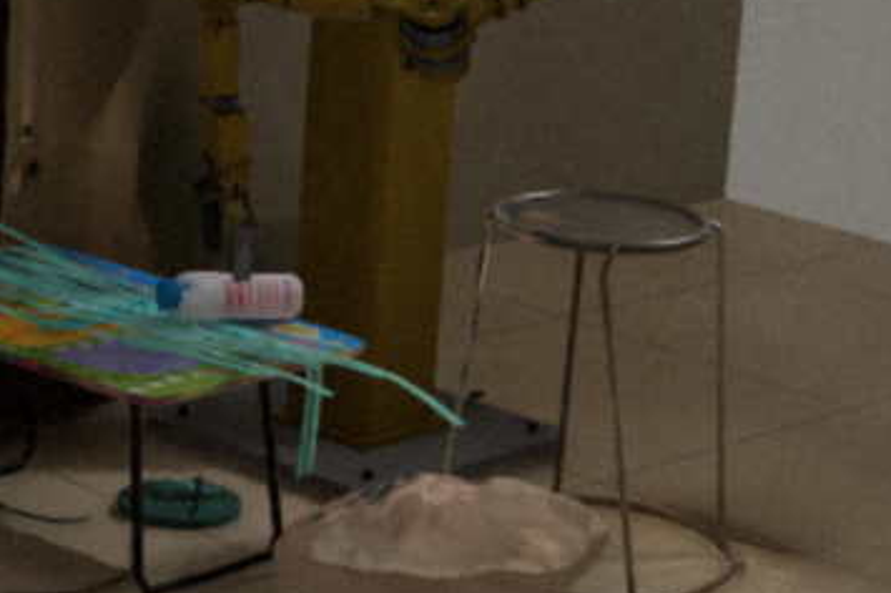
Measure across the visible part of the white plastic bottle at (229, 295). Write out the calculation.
Actual span ≈ 16.5 cm
Edges: (181, 295), (303, 295)
Span in pixels = 303 - 181 = 122 px
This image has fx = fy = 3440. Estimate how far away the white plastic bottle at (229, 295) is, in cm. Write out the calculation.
Depth = focal length * actual span / span in pixels = 3440 * 16.5 / 122 = 465.2 cm
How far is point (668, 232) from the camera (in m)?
4.455
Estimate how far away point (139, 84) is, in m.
4.965
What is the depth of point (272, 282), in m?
4.444
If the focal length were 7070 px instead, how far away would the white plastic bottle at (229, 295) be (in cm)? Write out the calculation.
Depth = focal length * actual span / span in pixels = 7070 * 16.5 / 122 = 956.2 cm
